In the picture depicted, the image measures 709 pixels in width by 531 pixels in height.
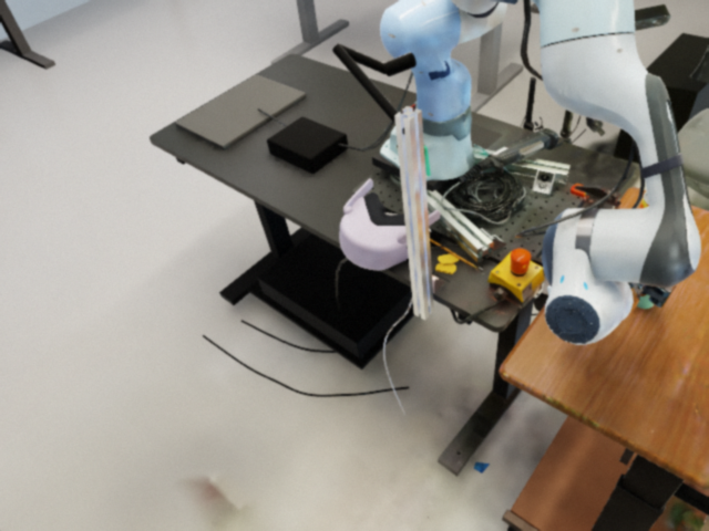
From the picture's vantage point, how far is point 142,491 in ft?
5.56

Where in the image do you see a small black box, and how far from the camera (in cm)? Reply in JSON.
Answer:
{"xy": [297, 143], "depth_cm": 146.9}

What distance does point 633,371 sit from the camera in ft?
3.15

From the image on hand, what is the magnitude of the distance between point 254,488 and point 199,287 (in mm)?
876

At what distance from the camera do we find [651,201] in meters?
0.69

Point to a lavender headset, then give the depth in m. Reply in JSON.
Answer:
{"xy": [373, 235], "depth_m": 1.160}

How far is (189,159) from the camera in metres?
1.56

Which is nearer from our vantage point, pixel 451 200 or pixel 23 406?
pixel 451 200

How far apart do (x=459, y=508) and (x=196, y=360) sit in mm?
1012

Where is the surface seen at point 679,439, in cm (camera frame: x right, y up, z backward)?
(49.9, -26.8, -87.1)

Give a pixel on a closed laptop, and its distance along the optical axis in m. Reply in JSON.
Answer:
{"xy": [240, 117], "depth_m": 1.651}

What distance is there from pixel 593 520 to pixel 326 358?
93.0 cm

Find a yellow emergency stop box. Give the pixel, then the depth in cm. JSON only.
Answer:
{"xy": [511, 274], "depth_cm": 106.9}

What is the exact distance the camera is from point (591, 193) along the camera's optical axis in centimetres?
124.9

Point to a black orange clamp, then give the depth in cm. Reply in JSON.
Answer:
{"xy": [584, 189], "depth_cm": 125.7}

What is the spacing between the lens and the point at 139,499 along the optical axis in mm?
1679

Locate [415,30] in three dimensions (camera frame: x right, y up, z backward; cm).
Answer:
(10.9, 41.7, -100.8)

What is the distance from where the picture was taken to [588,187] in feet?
4.08

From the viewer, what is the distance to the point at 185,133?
166.1 centimetres

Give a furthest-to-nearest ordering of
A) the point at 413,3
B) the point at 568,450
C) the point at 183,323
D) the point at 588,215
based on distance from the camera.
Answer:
the point at 183,323 → the point at 568,450 → the point at 413,3 → the point at 588,215

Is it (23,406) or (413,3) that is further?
(23,406)

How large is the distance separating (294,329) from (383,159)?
35.94 inches

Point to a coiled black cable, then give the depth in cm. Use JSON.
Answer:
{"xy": [501, 209], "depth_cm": 120.9}
